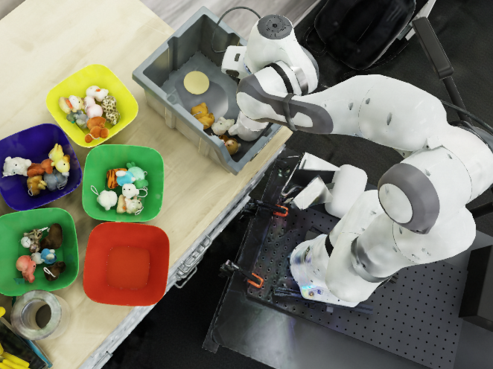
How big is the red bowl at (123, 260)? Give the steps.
Physical size ≈ 19.7 cm
Edges: (122, 305), (130, 222)
Apparent size = sqrt((130 - 122)^2 + (305 - 222)^2) = 83 px
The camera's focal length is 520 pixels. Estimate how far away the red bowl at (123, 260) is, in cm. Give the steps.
Distance = focal length * physical size / apparent size = 520 * 19.7 / 83 = 123.4 cm
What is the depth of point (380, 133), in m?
0.847
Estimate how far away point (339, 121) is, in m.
0.909
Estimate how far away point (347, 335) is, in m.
1.448
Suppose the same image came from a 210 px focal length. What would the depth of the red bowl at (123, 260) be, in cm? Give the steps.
Distance = focal length * physical size / apparent size = 210 * 19.7 / 83 = 49.8 cm
